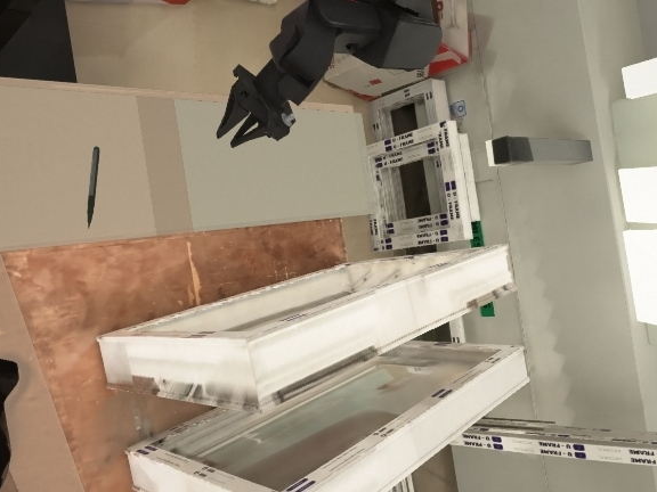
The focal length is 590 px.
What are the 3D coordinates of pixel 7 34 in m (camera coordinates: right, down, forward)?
(-0.690, -0.455, 1.236)

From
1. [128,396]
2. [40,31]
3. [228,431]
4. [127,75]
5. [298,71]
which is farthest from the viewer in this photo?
[127,75]

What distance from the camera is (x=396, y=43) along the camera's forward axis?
3.089ft

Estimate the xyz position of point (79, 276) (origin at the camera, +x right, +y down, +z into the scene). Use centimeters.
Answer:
(-36.9, 4.5, 85.7)

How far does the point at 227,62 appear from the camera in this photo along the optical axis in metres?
2.244

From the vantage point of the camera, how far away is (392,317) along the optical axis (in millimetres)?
774

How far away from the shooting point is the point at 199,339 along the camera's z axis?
2.182ft

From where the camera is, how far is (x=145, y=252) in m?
0.936

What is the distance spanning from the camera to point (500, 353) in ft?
3.363

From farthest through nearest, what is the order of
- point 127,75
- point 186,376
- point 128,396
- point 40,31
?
point 127,75 → point 40,31 → point 128,396 → point 186,376

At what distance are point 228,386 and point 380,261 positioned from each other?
570 millimetres

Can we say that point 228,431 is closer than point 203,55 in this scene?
Yes

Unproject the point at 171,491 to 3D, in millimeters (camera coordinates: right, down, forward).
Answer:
(-214, 336, 796)

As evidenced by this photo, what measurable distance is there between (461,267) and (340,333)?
0.280 m

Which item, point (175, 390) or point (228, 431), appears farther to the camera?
point (228, 431)

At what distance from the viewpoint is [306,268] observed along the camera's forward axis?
118.1 centimetres

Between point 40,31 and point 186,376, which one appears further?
point 40,31

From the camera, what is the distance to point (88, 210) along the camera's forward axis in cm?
86.1

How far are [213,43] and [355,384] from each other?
5.185ft

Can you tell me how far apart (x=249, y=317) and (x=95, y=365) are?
28.1cm

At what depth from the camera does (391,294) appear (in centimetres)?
77.7

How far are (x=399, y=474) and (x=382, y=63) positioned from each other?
24.29 inches

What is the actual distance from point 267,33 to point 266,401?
6.816ft
